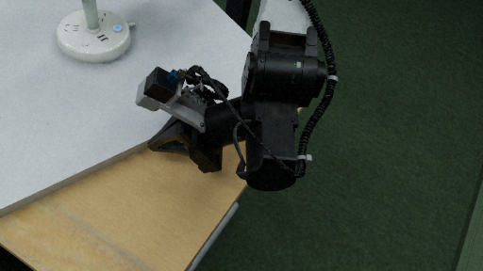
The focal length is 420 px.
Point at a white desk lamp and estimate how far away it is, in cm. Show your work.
Position in the image: (97, 29)
Opposite edges: (63, 17), (124, 52)
Apparent span = sqrt((124 - 63)^2 + (52 - 17)^2) = 70 px
Real span ≈ 11.9 cm
Distance = focal length * real span / apparent span = 420 * 11.9 / 70 = 71.4 cm
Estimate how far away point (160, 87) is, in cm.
47.3
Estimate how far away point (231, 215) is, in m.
1.192
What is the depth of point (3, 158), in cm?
56.1
